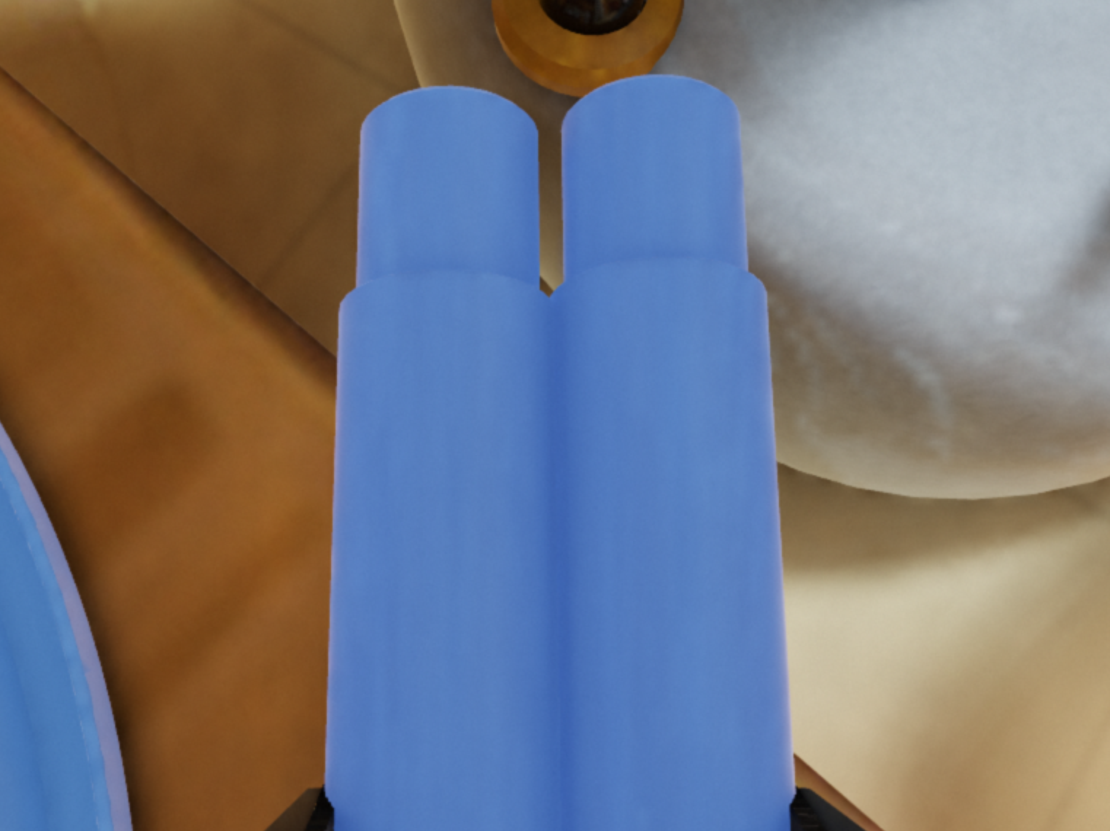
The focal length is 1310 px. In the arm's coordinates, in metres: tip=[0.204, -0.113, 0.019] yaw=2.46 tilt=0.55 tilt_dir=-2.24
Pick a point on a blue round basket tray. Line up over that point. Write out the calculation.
Blue round basket tray: pixel (72, 769)
Where the gripper would land: (537, 810)
Error right in the image ≈ -0.066 m
Error up in the image ≈ 0.005 m
Image right, in the arm's axes = (cos(yaw), sin(yaw)) = (cos(2.46), sin(2.46)) = (-0.777, 0.630)
Image up, in the arm's axes = (-sin(yaw), cos(yaw)) = (-0.630, -0.777)
Move = error right × image right + error up × image up = -0.066 × (-0.777, 0.630) + 0.005 × (-0.630, -0.777) = (0.048, -0.045) m
New position = tip + move = (0.204, -0.113) + (0.048, -0.045) = (0.252, -0.158) m
Distance to move = √(0.048² + (-0.045)²) = 0.066 m
Lined up before the move (within 0.02 m)? 0.066 ≥ 0.02, so no
